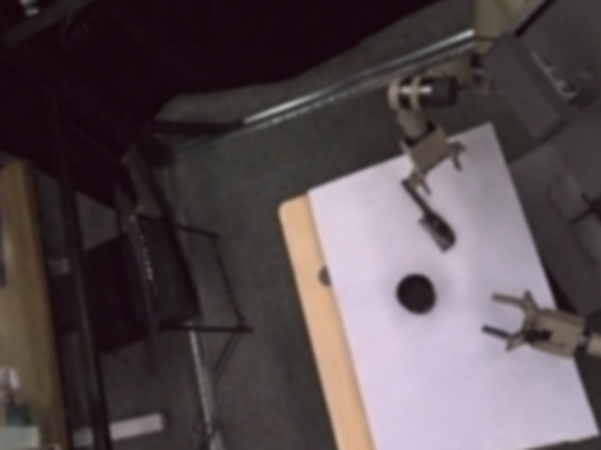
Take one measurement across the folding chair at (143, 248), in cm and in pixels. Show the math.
Actual span: about 50.6 cm
Edges: (120, 179), (172, 330)
Apparent span = sqrt((172 - 120)^2 + (330 - 179)^2) = 160 px
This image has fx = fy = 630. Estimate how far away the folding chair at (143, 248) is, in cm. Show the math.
Distance from the camera = focal length * actual span / apparent span = 630 * 50.6 / 160 = 199.2 cm
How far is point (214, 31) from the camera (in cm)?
216.0
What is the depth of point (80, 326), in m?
1.869
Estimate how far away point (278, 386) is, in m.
2.388
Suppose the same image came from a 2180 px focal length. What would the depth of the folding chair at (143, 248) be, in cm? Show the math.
Distance from the camera = focal length * actual span / apparent span = 2180 * 50.6 / 160 = 689.4 cm
